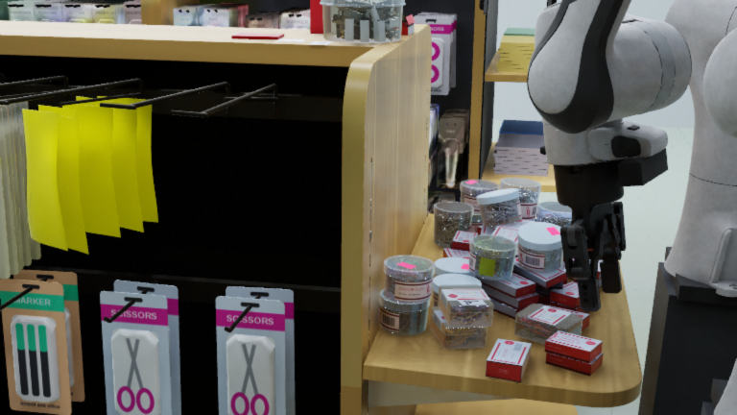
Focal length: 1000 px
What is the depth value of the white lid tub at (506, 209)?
139 cm
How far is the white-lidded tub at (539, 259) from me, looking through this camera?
125 cm
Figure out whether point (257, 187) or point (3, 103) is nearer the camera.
point (3, 103)
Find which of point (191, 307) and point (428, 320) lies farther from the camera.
point (191, 307)
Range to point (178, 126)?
136 cm
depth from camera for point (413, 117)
141 cm
